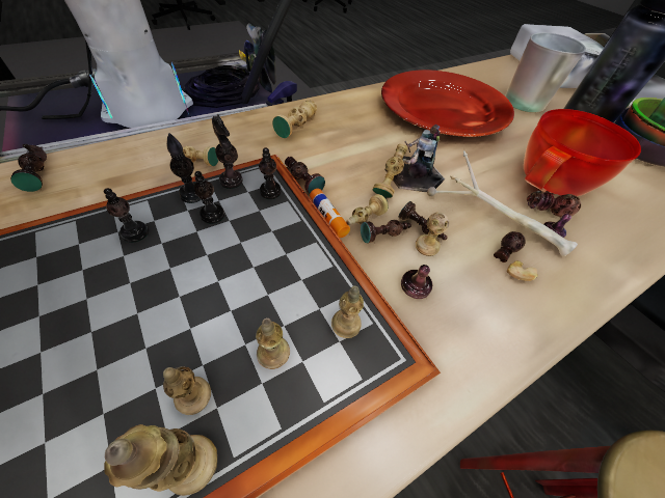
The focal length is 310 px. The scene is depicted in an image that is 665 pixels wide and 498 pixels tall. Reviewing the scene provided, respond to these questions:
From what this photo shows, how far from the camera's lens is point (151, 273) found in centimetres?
33.4

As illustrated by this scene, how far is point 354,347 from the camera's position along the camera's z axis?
29.9cm

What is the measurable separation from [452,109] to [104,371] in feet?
2.257

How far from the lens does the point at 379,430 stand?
0.275m

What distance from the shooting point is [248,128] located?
1.806 ft

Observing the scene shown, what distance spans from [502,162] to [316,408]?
49.9 cm

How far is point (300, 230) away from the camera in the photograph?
15.14 inches

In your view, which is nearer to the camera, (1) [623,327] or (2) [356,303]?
(2) [356,303]

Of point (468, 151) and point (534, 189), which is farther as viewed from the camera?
point (468, 151)

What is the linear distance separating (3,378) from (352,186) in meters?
0.423

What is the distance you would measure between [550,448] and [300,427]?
1.353 metres

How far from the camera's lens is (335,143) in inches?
21.22

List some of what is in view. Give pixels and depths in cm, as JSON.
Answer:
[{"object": "red plate", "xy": [480, 105], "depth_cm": 65.0}]

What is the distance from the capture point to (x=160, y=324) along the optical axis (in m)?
0.300

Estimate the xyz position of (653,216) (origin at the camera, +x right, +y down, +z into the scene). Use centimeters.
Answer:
(48.8, -5.0, 47.8)

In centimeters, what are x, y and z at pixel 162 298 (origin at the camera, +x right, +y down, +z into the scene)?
(-17.2, 5.0, 31.7)

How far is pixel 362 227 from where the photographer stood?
1.324 feet

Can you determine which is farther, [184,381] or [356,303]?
[356,303]
